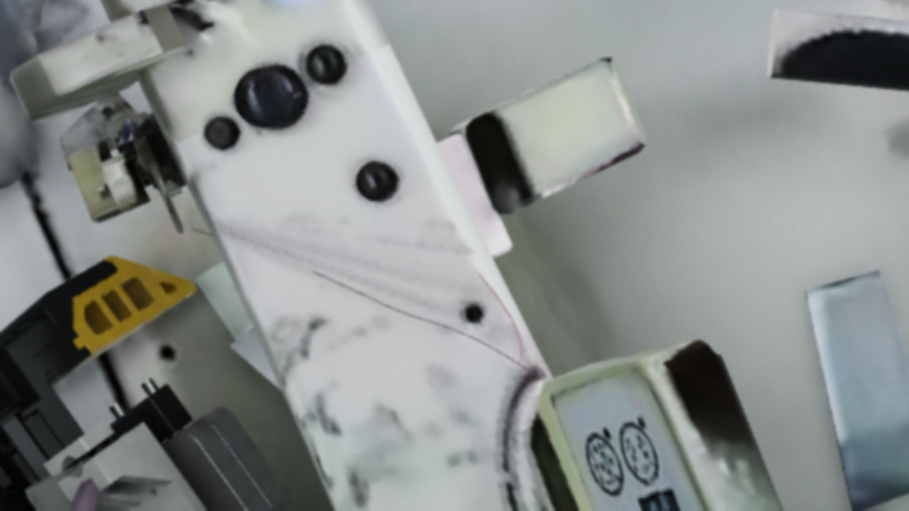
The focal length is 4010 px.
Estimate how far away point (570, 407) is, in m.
1.170
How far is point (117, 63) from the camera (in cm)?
117.2
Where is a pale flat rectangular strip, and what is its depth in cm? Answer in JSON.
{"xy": [846, 312], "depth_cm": 143.1}
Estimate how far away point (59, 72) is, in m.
1.175
